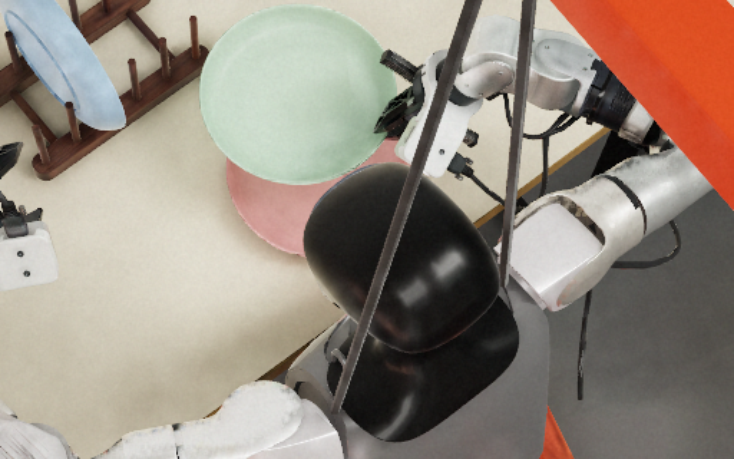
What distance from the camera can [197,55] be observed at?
1.787 metres

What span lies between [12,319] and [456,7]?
1.855 ft

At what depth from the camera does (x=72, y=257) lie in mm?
1729

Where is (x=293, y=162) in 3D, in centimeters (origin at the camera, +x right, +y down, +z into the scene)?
(-7.1, -6.4, 169.5)

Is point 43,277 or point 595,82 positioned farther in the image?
point 595,82

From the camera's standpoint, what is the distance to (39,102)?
1789 millimetres

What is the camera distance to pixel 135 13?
71.51 inches

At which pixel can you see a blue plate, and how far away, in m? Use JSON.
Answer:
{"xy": [33, 26], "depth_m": 1.622}

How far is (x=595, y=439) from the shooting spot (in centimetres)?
248.3

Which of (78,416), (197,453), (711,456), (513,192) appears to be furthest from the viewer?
(711,456)

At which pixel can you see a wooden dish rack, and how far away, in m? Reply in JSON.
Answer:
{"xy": [154, 95], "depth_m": 1.778}

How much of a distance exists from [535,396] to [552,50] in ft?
1.004

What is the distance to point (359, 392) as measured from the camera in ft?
4.470

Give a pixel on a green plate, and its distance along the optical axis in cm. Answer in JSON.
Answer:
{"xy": [277, 88], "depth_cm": 172.1}

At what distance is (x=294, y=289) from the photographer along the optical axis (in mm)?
1729

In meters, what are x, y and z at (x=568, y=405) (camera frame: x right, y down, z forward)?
(0.287, 0.251, 2.500)

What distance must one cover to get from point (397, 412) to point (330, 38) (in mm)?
516

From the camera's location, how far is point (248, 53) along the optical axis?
173.1 centimetres

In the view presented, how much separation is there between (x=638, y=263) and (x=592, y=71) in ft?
0.566

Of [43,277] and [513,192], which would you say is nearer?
[513,192]
